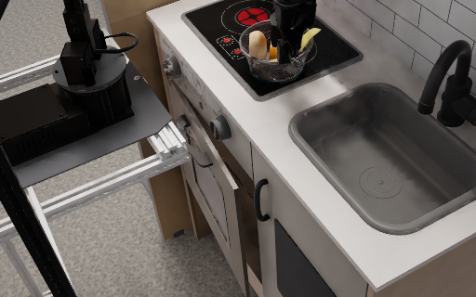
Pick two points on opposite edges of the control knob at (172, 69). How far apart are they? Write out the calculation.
Physical size ≈ 3.6 cm
Edges: (167, 58), (176, 77)
Apparent size = √((176 − 167)² + (77 − 58)²) = 21 px
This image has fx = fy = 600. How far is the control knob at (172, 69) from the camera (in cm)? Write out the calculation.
Depth = focal length × physical size ÷ apparent size = 600 × 3.6 ÷ 21 = 102.9 cm
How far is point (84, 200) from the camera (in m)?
0.805
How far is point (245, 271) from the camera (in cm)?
108.1
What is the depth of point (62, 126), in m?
0.807
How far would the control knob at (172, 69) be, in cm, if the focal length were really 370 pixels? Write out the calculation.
Depth = focal length × physical size ÷ apparent size = 370 × 3.6 ÷ 21 = 63.4 cm
